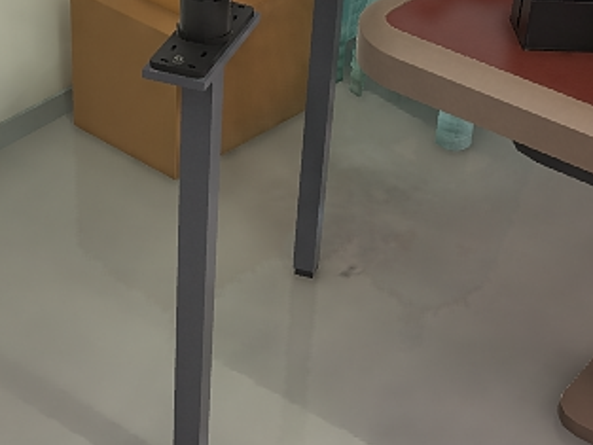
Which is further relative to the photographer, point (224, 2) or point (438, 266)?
point (438, 266)

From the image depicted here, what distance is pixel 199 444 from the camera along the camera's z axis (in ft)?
6.907

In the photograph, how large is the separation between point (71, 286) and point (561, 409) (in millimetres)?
944

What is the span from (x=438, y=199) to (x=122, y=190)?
2.208ft

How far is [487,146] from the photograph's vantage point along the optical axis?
3119mm

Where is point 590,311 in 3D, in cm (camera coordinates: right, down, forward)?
(57.7, 17.6, 263.0)

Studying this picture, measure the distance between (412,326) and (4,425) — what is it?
2.494 ft

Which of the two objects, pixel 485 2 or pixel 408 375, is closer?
pixel 485 2

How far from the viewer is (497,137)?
315.7 centimetres

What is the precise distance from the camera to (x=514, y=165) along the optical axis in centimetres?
305.8

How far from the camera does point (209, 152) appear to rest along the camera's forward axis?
180.0cm

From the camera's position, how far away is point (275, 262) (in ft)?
8.861

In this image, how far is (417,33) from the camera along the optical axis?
183.4 centimetres

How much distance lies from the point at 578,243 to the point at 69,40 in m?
1.203

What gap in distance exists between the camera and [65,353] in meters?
2.443

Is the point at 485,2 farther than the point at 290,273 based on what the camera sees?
No

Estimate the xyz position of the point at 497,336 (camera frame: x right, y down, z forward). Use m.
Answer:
(0.380, 0.216, 2.551)

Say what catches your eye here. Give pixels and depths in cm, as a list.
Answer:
- black rectangular box [586,10]: 178.6 cm
